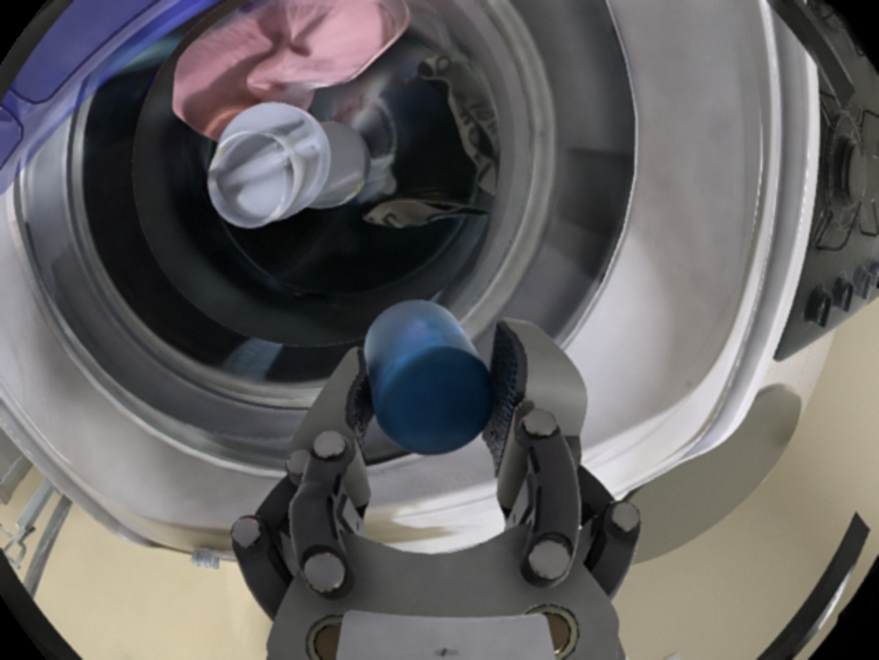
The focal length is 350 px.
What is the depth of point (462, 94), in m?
0.287
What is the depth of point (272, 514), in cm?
7.7
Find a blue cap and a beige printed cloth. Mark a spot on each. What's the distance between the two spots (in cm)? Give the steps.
Blue cap: at (427, 382), depth ≈ 10.5 cm
Beige printed cloth: at (475, 139), depth ≈ 30.8 cm
Difference in the image plane ≈ 20.4 cm
Depth difference = 30.8 - 10.5 = 20.3 cm
Straight-line distance = √(difference in the image plane² + depth difference²) = √(20.4² + 20.3²) = 28.8 cm
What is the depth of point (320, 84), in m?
0.239
